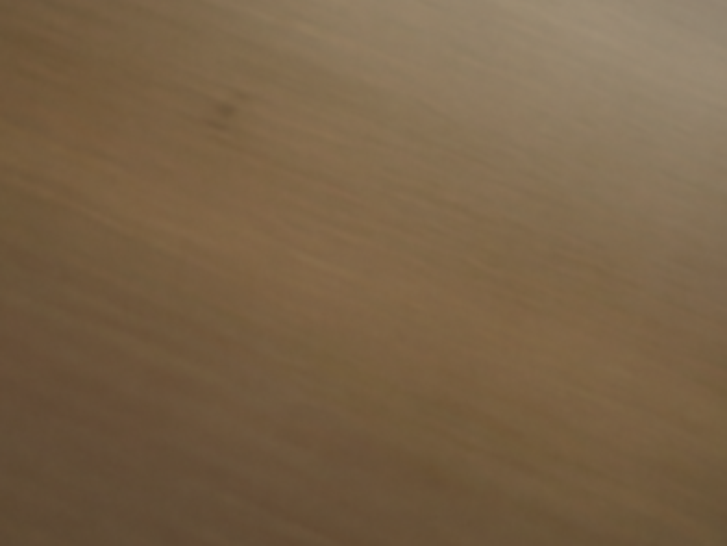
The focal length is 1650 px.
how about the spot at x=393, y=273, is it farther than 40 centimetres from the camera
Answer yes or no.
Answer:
No.
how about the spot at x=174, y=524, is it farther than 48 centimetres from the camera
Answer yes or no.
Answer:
No.
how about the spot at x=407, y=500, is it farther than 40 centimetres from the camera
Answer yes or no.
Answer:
No.
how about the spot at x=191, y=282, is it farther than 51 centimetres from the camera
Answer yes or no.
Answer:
No.
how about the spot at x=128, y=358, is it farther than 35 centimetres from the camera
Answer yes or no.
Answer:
No.
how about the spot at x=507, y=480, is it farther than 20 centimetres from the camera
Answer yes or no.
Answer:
Yes.
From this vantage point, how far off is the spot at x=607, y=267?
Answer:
26.8 centimetres.
